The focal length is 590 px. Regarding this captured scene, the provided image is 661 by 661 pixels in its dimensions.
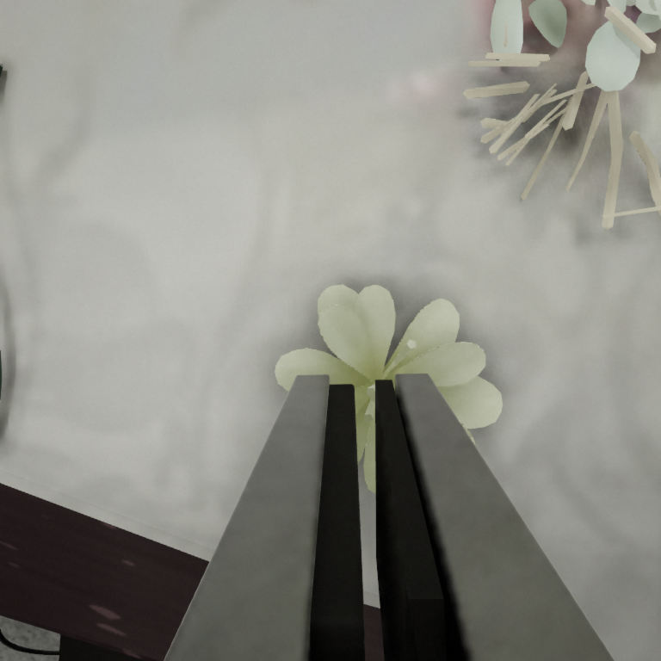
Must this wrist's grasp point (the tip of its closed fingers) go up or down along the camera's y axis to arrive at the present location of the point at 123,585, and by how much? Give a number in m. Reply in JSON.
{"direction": "down", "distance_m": 0.164}

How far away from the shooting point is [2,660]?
1030mm

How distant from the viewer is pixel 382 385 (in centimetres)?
6.8

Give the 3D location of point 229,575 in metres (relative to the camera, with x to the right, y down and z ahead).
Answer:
(-0.006, 0.015, 0.035)

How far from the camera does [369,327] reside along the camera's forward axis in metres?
0.088

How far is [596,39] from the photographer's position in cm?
7.3

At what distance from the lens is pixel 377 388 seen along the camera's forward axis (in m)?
0.067

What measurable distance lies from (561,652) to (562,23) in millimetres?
87

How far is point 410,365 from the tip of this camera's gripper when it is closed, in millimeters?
21

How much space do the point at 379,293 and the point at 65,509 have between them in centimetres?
40.1

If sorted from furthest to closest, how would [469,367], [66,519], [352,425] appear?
[66,519], [469,367], [352,425]

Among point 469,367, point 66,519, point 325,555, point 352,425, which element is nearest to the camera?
point 325,555

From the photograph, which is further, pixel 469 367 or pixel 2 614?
pixel 2 614

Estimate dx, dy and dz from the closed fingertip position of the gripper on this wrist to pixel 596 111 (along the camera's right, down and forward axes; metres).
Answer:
(0.033, -0.048, 0.008)

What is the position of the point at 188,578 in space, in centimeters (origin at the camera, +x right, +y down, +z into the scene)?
(-10.0, 17.5, 41.6)

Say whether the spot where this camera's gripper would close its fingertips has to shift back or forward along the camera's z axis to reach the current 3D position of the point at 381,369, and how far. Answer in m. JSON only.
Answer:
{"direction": "forward", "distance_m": 0.018}

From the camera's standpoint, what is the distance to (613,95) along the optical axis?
7.5 centimetres

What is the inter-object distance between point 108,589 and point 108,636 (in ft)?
0.121

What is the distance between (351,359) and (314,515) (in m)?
0.047

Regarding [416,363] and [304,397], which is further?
[416,363]

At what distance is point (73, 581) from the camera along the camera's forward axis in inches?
16.52

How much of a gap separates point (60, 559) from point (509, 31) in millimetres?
446

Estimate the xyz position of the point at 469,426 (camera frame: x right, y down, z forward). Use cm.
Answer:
(2.1, 1.4, 8.9)

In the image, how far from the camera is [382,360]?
0.091m

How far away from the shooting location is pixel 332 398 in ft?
0.216

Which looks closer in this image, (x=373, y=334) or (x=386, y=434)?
(x=386, y=434)

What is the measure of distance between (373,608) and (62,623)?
0.224 meters
